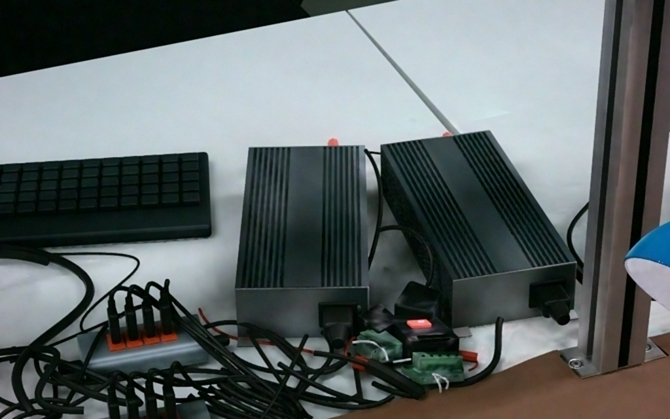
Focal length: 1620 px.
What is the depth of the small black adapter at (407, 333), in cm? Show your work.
Actual size ≈ 7.6 cm
Edge pixels: (356, 340), (450, 329)
Size in pixels = sqrt((450 - 356)^2 + (340 - 329)^2) = 95 px
Distance = focal length * actual size / size in pixels = 1620 * 7.6 / 95 = 129.6 cm
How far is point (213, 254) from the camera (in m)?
1.456
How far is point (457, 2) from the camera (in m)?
1.906
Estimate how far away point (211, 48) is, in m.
1.817
